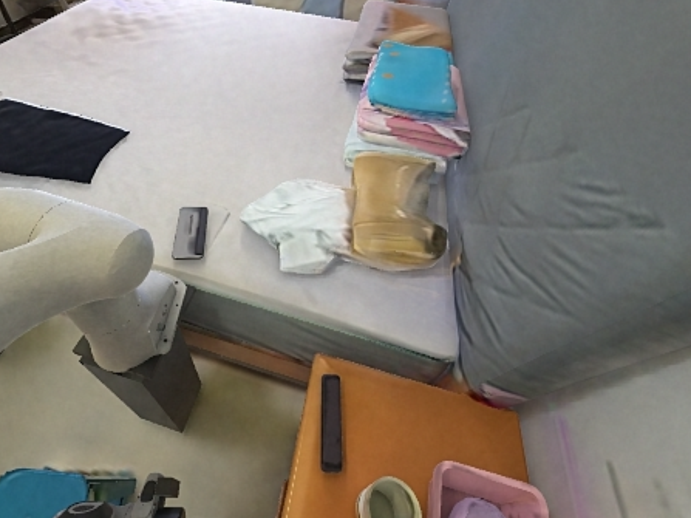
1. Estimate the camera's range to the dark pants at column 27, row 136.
Approx. 89.3 cm.
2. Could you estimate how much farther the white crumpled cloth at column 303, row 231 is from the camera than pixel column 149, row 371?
Approx. 20.0 cm.
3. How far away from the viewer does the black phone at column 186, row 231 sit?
Approx. 83.8 cm.
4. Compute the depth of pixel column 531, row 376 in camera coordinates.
Approx. 67.5 cm.
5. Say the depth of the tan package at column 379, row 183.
Approx. 97.7 cm.
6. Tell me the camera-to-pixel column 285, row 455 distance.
Approx. 111.8 cm.
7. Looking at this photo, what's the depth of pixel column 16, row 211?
Approx. 36.0 cm.
